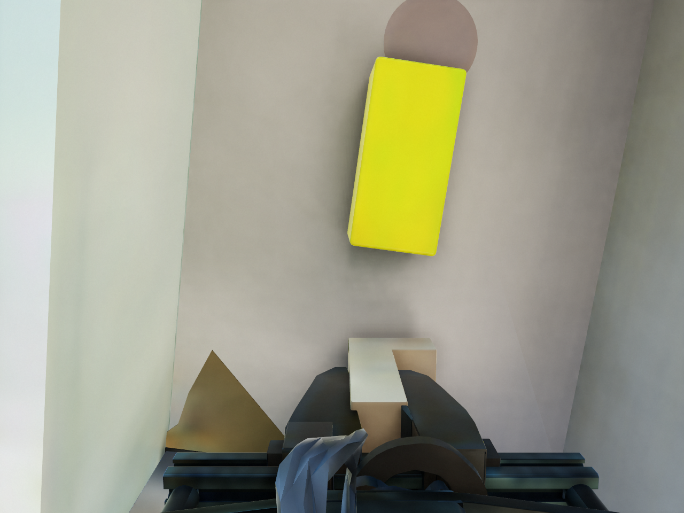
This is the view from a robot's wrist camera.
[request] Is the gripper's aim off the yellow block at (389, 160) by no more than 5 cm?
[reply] No.
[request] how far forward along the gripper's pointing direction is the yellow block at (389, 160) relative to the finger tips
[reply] About 0.9 cm.
